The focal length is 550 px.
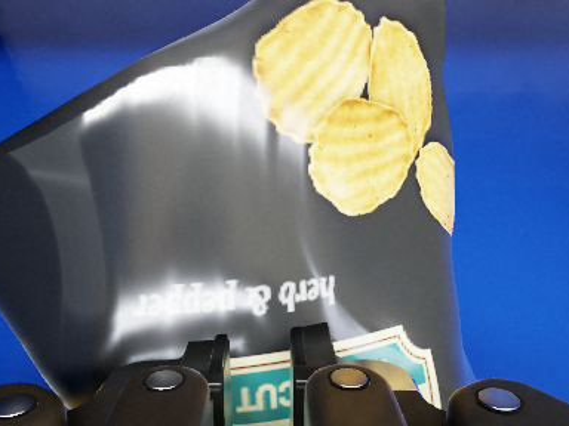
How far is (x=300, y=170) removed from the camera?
0.098m

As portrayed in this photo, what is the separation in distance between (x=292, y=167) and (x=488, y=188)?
17.9 cm

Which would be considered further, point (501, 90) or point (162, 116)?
point (501, 90)

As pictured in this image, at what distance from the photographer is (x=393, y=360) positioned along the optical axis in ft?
0.354

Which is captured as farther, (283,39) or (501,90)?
(501,90)

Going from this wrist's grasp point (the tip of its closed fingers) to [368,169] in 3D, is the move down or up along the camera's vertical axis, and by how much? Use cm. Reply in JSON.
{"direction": "up", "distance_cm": 3.6}

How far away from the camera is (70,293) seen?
92 millimetres

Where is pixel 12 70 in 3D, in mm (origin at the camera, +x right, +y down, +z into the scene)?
(-154, -81, 307)

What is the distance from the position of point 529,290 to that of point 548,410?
16.1 centimetres

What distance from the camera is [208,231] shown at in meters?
0.091

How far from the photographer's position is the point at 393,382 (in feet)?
0.278

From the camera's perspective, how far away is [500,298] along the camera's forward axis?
0.697 ft

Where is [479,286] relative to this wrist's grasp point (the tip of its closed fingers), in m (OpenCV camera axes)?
(0.081, 0.002, 0.096)

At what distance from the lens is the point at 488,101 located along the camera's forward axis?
293mm

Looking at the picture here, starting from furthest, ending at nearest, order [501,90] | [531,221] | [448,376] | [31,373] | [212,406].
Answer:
[501,90] → [531,221] → [31,373] → [448,376] → [212,406]

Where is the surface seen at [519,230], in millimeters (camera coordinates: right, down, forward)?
(99, 7, 235)

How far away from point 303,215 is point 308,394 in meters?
0.035

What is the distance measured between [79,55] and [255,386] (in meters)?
0.277

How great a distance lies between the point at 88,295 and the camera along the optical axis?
0.092 m

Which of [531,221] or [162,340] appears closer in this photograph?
[162,340]

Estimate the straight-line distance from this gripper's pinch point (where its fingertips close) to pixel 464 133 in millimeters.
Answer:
194

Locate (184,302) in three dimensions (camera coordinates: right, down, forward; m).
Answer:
(-0.017, 0.015, 0.092)

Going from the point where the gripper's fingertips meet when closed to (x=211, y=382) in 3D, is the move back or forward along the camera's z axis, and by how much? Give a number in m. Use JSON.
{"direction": "back", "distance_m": 0.038}

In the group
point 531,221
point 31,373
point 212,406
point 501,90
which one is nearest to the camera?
point 212,406

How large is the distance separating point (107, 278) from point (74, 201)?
14 mm

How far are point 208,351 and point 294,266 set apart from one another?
2.1 cm

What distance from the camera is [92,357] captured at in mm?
93
